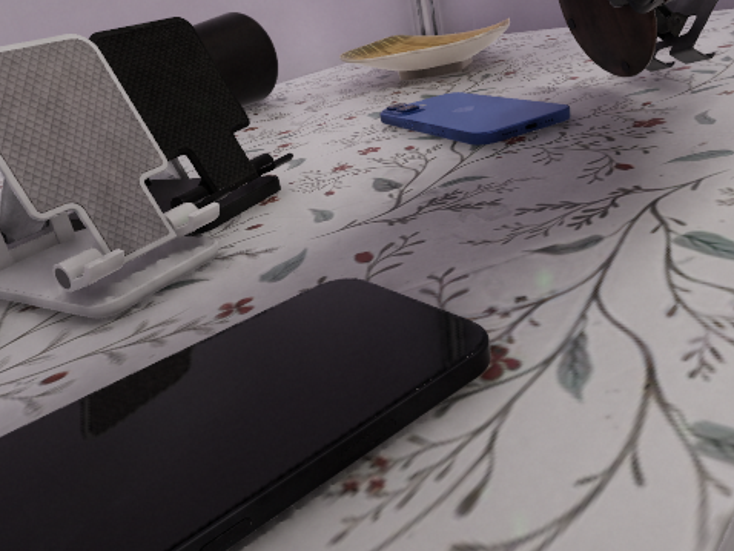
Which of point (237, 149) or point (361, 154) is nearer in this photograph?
point (237, 149)

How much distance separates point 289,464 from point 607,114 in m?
0.332

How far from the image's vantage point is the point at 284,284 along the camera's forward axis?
9.97 inches

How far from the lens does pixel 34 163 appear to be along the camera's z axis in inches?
9.89

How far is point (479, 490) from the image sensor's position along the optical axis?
0.137m

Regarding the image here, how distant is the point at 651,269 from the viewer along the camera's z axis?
0.679 feet

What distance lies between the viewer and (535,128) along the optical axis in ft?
1.271

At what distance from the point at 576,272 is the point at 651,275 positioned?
0.91 inches

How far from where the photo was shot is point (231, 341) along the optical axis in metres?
0.194

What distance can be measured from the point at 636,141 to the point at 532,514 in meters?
0.258

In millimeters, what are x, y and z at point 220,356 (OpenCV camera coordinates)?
(-41, 23, 187)

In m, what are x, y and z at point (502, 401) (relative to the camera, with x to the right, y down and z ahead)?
(0.033, 0.031, 0.162)

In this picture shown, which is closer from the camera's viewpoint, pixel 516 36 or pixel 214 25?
pixel 214 25

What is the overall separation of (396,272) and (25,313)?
158mm

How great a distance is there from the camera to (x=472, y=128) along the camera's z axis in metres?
0.393

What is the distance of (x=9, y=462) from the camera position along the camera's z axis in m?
0.158

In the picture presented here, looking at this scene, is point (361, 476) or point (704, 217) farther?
point (704, 217)

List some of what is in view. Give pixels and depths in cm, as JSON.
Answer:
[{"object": "black phone", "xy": [155, 494], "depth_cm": 13.9}]
